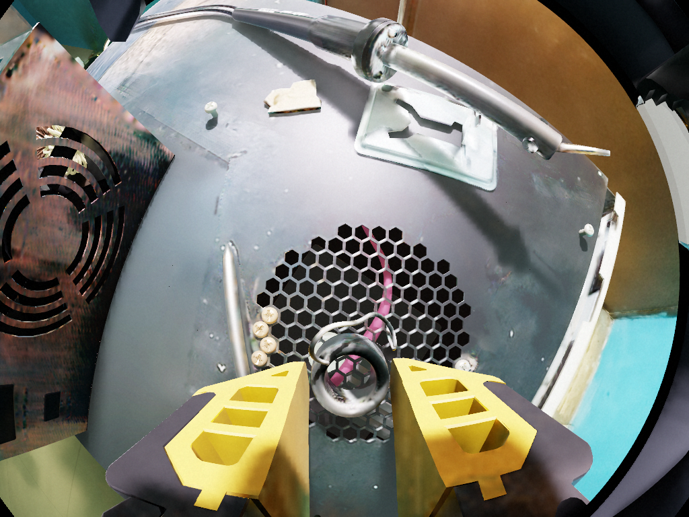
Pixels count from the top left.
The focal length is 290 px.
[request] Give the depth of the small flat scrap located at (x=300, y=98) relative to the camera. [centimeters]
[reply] around 10.9 cm
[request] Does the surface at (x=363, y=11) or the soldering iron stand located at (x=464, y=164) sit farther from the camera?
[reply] the surface at (x=363, y=11)
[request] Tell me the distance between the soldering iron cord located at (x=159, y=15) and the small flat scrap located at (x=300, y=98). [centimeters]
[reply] around 14.9 cm
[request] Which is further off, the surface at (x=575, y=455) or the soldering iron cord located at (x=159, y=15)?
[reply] the soldering iron cord located at (x=159, y=15)
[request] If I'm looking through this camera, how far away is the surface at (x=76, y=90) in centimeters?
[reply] around 4.8 cm
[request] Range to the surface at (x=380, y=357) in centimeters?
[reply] around 8.2 cm
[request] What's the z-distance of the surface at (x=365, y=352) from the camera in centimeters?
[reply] around 8.1 cm
